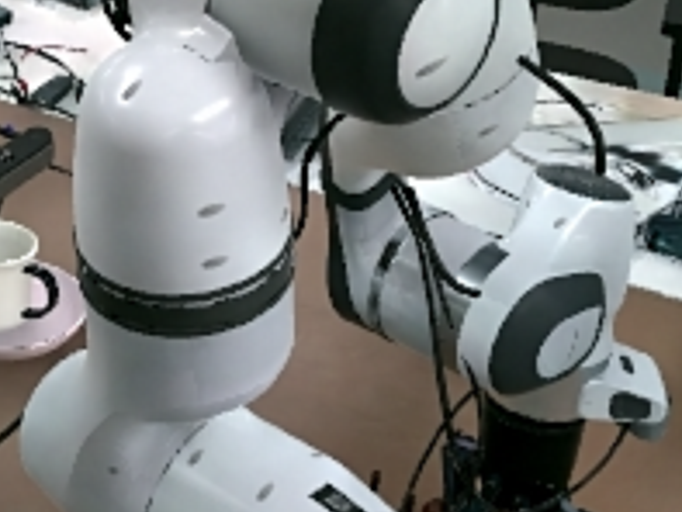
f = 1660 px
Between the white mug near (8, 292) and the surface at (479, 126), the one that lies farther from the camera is the white mug near (8, 292).
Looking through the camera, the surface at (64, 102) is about 7 feet away.
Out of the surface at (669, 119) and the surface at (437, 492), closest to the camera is the surface at (437, 492).
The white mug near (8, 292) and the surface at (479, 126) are 3 feet apart.
